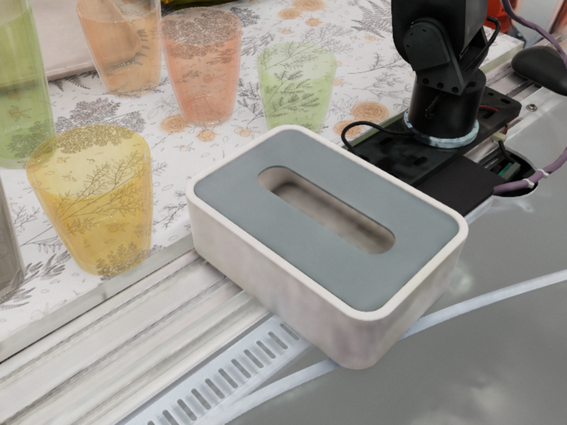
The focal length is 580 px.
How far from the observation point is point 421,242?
1.296 feet

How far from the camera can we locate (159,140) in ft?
1.893

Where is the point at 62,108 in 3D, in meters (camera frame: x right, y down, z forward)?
(-0.232, -0.109, 0.613)

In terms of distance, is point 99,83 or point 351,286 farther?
point 99,83

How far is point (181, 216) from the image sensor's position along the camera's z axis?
50.0 cm

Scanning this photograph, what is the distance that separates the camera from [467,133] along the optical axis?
0.547 metres

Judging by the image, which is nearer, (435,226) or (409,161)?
(435,226)

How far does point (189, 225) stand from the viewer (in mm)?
493

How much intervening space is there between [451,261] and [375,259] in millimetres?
59

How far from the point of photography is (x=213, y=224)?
414 millimetres

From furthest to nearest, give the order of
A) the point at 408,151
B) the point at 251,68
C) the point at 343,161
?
the point at 251,68
the point at 408,151
the point at 343,161

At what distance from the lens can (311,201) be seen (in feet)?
1.669

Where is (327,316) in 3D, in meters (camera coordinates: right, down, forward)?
(0.028, 0.066, 0.368)

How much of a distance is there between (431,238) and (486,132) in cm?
21.8

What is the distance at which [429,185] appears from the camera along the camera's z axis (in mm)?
524

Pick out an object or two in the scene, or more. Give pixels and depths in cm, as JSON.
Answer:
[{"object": "small salmon pink glass", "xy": [194, 52], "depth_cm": 52.2}, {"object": "small green glass", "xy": [293, 82], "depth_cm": 51.2}, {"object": "short amber glass", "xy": [110, 233], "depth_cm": 41.0}, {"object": "grey box", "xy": [361, 351], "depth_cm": 37.3}]

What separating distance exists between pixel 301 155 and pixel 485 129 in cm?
21.6

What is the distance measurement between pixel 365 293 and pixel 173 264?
171 mm
